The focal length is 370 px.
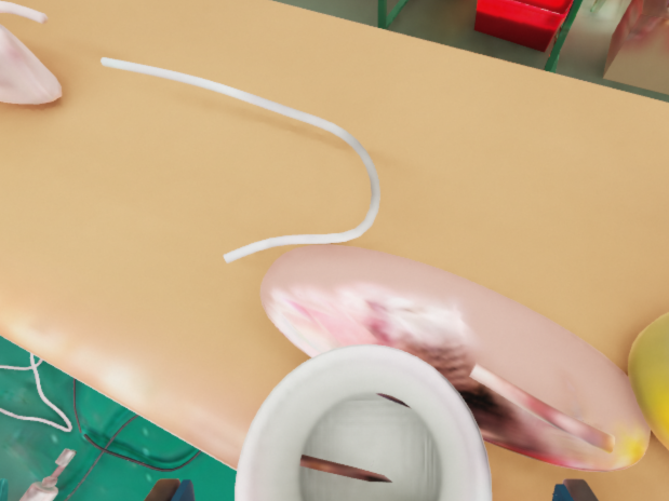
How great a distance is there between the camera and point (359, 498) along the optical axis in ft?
0.449

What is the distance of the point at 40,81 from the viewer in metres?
0.261

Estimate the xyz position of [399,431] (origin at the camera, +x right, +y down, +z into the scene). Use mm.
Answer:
(29, 73, 146)

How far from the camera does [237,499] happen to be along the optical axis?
0.094 m

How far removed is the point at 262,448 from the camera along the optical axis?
3.92 inches

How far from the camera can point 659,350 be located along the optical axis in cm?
12.5

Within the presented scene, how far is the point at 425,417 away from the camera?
5.36 inches

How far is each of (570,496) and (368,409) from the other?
0.260 feet

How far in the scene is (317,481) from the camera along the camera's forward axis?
5.59 inches

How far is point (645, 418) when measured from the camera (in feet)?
0.434

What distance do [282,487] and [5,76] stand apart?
286 millimetres

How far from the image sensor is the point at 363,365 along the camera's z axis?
0.362 ft

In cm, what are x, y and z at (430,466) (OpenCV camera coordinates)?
(4.0, 8.3, 13.8)

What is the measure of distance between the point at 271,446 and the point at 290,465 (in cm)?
3.0

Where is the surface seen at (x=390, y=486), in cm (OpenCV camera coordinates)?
(2.4, 8.9, 13.7)
